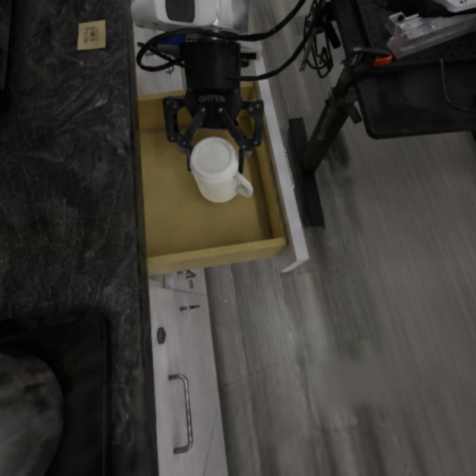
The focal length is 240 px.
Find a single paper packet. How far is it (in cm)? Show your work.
Location: (95, 35)
Endpoints: (78, 36), (105, 34)
Apparent span = sqrt((105 - 78)^2 + (36 - 34)^2) = 27 px
Physical span: about 4.6 cm
Depth = focal length * physical span / apparent span = 240 * 4.6 / 27 = 40.9 cm
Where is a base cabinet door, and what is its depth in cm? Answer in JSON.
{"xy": [213, 468], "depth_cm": 64.3}
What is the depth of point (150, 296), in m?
0.368
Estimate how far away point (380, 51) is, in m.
0.510
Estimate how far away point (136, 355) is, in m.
0.285
